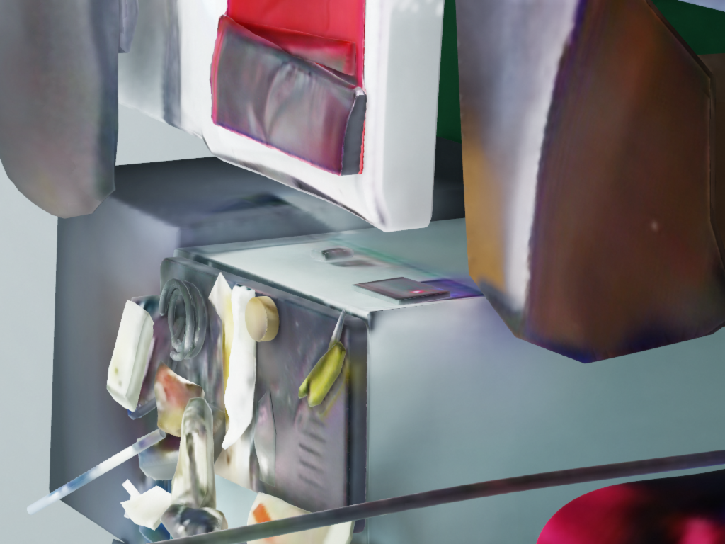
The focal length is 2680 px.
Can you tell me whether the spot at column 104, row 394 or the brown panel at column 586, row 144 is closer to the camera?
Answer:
brown panel at column 586, row 144
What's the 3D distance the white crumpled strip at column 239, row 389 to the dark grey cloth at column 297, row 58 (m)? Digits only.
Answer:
0.49
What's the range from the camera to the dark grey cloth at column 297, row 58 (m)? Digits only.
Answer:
3.38
